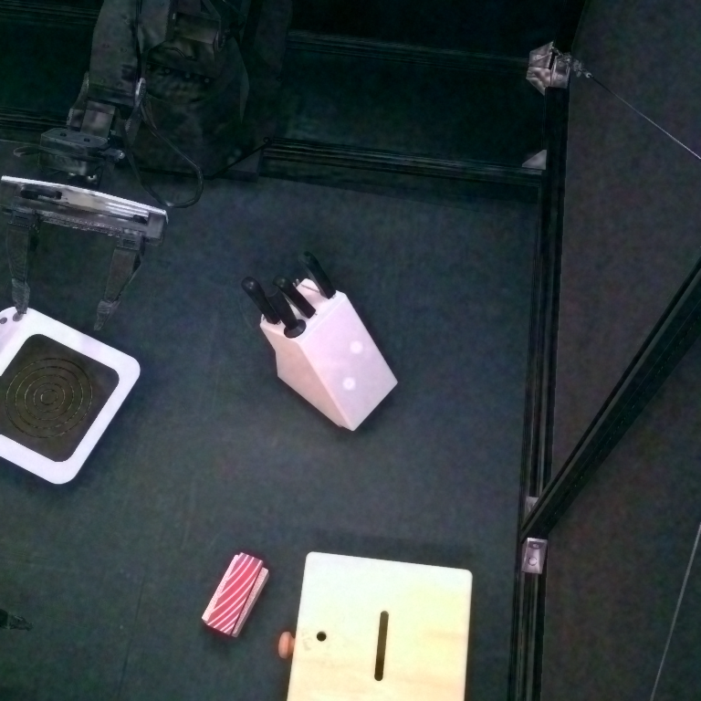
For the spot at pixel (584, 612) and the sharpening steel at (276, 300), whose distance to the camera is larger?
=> The sharpening steel at (276, 300).
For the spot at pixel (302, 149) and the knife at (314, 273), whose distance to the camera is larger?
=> The spot at pixel (302, 149).
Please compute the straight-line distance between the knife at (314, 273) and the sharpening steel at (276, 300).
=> Around 1.9 inches, point to point.
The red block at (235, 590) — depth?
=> Depth: 39.7 inches.
